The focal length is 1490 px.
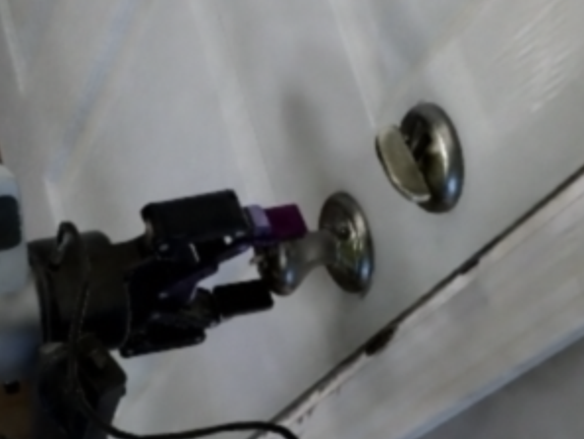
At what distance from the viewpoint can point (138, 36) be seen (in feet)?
4.246

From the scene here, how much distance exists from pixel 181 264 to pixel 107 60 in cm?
55.5

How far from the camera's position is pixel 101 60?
141.8 centimetres

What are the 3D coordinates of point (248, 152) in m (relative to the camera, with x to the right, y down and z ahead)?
(-0.033, -0.050, 1.119)

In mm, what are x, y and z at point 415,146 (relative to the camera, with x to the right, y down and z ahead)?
(69, -41, 837)

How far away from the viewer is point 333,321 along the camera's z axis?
3.341ft

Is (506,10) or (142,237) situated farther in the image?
(142,237)

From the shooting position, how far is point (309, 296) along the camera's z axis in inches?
41.27

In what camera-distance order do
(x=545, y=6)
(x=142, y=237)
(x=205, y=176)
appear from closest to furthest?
(x=545, y=6) < (x=142, y=237) < (x=205, y=176)

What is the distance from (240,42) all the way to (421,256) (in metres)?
0.275

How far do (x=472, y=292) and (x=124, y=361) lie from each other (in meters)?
0.759

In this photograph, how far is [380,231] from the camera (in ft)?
3.049

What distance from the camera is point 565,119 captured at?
726 mm

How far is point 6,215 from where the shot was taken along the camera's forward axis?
84.2 centimetres

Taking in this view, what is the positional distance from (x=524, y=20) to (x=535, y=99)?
0.129 feet

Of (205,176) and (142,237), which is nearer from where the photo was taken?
(142,237)

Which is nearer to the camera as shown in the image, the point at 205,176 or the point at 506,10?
the point at 506,10

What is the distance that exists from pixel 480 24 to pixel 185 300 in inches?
10.71

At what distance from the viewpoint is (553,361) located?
29.90 inches

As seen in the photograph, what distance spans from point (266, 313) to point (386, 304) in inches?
8.14

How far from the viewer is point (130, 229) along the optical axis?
1.412 m

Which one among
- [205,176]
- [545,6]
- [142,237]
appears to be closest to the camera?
[545,6]

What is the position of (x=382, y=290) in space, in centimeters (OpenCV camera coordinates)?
(5.7, 4.5, 94.1)
